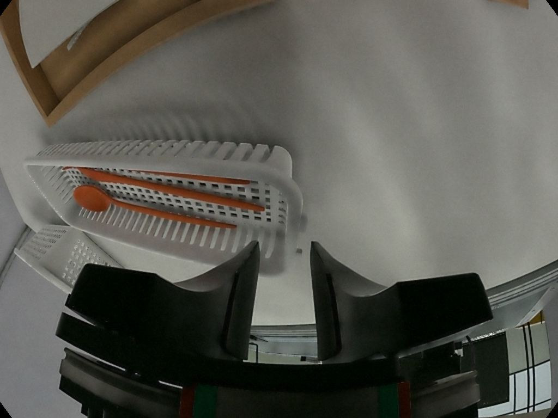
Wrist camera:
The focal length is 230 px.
**How far in front of the tool tip does the orange spoon @ (100, 201) sit along the gripper's pointing direction, ignoring sideways offset, in mm? Answer in JSON.**
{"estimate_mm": 51}

**quick check: the orange spoon @ (100, 201) left or right of the tool tip
Answer in JSON.**
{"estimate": "left"}

**Along the gripper's pointing direction, would the orange knife lie beyond a 70 mm advance? Answer in JSON.**
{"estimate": false}

